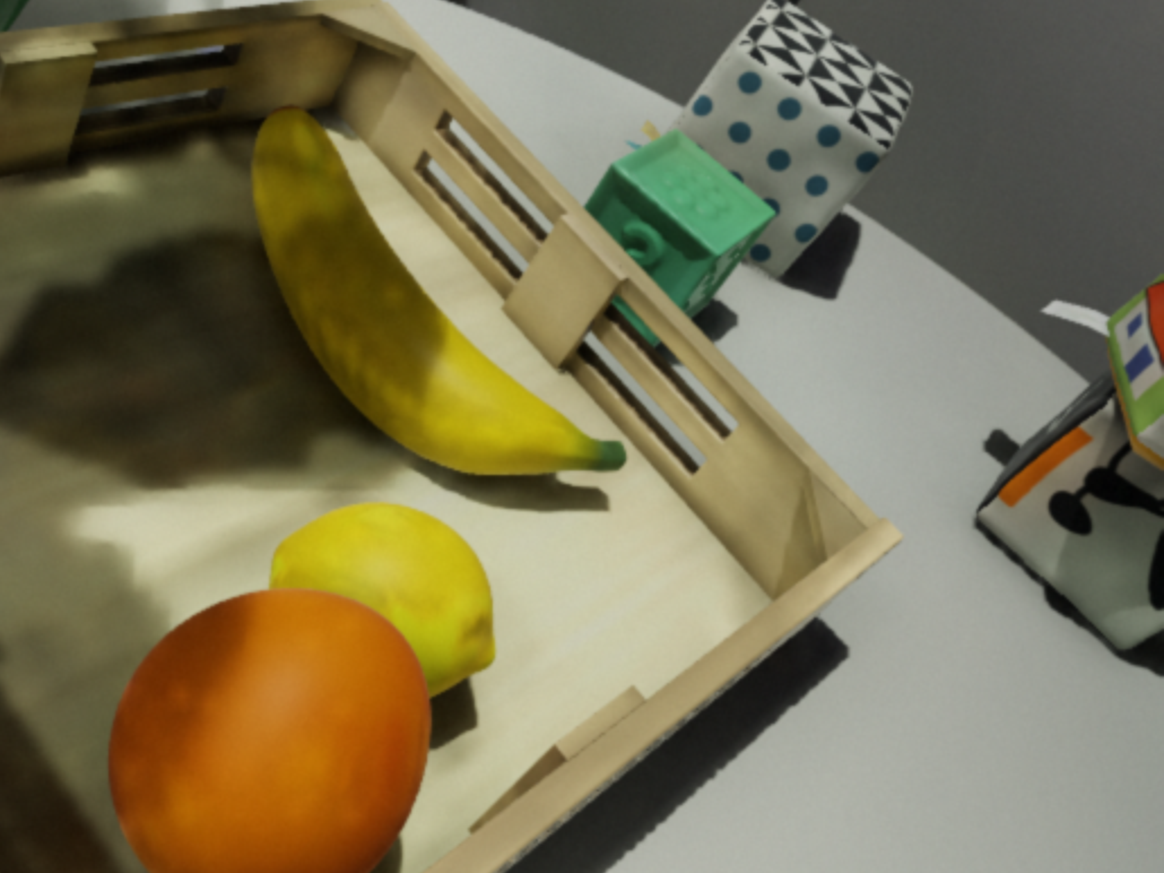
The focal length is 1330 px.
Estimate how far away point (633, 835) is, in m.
0.376
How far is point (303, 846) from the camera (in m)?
0.271
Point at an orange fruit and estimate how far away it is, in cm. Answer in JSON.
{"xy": [324, 711], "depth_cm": 27.4}
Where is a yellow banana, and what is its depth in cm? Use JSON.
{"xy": [468, 412], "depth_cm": 41.1}
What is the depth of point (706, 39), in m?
1.324
